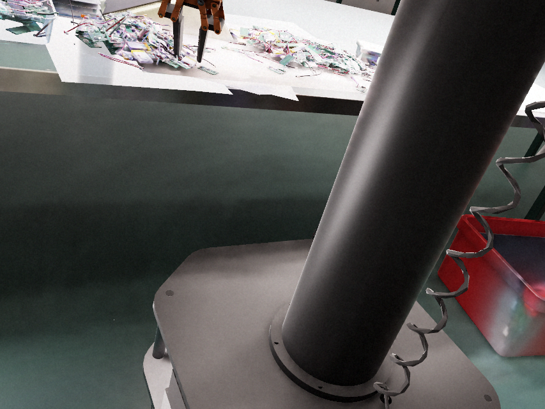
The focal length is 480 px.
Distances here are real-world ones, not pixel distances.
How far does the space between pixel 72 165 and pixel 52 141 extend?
186 mm

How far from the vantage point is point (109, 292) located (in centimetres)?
125.2

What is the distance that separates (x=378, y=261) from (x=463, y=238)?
3.777 feet

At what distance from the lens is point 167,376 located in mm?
784

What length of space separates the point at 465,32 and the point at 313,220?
1.399 m

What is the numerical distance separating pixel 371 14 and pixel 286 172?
0.745 m

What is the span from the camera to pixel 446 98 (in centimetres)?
45.1

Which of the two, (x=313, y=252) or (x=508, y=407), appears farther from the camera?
(x=508, y=407)

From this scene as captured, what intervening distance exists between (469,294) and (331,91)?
0.988 meters

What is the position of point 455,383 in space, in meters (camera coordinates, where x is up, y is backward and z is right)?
(-0.276, -0.730, 0.282)

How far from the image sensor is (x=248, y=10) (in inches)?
52.47

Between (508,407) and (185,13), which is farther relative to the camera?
(508,407)

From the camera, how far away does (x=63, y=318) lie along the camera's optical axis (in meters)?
1.147

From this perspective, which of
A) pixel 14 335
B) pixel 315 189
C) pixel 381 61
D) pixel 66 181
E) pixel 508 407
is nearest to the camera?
pixel 381 61

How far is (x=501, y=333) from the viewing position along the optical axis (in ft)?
4.604

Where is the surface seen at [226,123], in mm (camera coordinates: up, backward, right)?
(399, -2377, -227)

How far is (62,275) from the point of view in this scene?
4.145ft

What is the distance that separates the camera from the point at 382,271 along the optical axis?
555 millimetres

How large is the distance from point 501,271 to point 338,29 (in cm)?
87.2

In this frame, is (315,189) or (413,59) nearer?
(413,59)

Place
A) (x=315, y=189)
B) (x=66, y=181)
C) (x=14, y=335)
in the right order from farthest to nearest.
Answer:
(x=315, y=189), (x=66, y=181), (x=14, y=335)

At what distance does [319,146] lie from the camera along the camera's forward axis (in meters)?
2.431

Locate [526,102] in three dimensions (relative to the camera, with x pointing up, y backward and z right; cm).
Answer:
(26.8, -124.2, 66.8)
